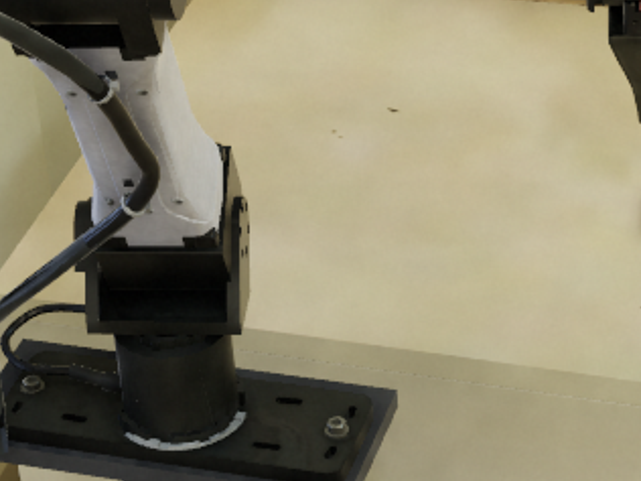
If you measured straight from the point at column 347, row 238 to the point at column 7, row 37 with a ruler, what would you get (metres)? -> Around 0.51 m.
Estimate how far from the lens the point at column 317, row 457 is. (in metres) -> Around 1.36 m.
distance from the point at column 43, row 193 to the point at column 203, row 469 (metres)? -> Around 0.68 m.
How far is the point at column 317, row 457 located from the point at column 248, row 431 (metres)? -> Around 0.04 m.
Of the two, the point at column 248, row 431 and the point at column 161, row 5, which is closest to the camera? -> The point at column 161, row 5.
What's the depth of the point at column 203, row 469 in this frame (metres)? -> Around 1.37 m.
